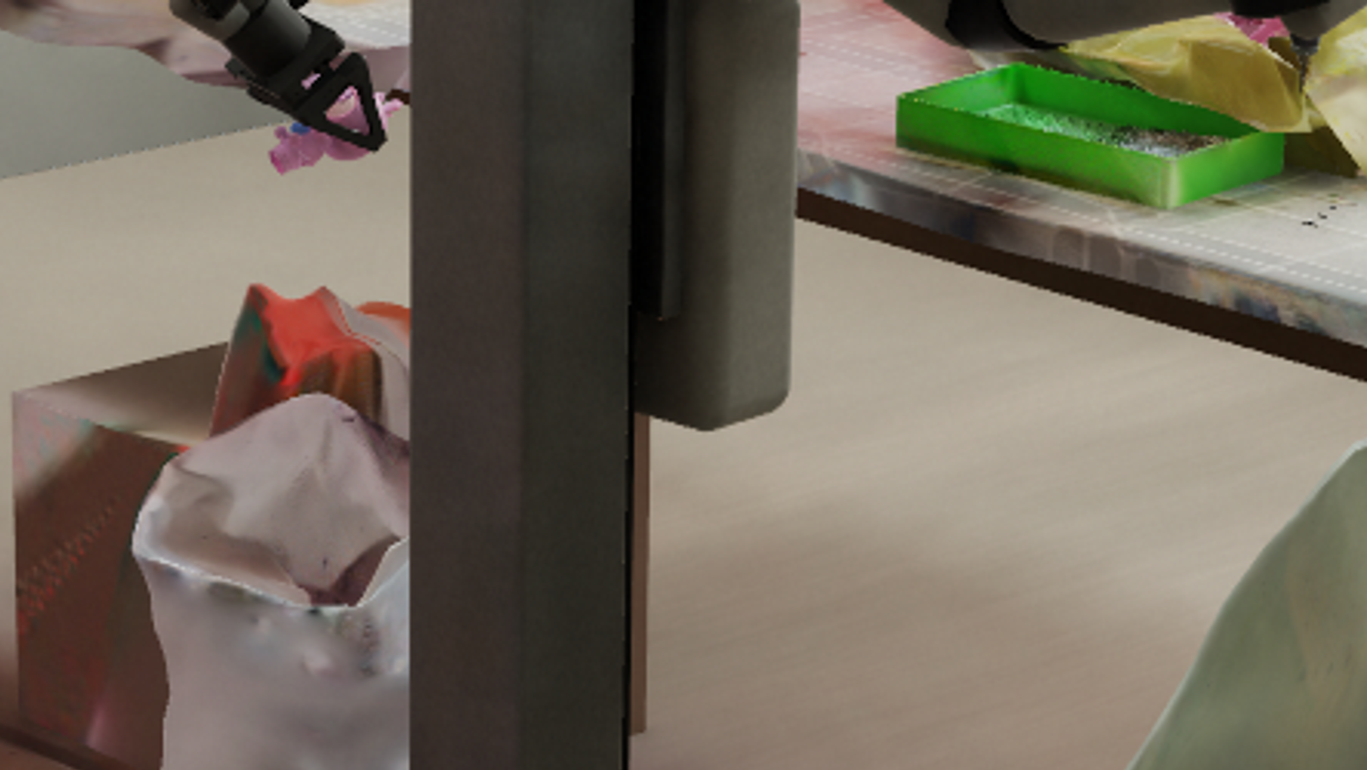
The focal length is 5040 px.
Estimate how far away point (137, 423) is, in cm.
435.9
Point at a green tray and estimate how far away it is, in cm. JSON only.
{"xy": [989, 130], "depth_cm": 357.9}
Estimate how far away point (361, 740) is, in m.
3.747
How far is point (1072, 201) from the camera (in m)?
3.504
